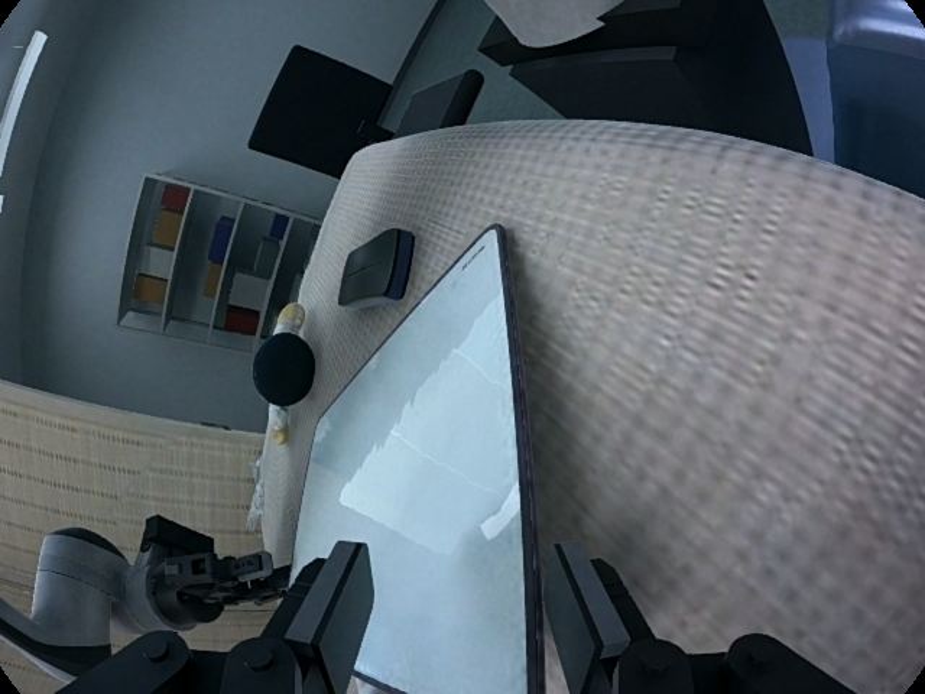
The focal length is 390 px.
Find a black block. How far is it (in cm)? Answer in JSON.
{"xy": [383, 262], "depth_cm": 28.1}
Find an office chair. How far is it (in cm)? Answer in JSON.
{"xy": [334, 94], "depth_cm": 117.3}
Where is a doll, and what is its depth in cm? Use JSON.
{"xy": [272, 376], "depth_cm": 39.7}
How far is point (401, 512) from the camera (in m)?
0.165
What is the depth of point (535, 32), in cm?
16.5
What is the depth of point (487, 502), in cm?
12.0
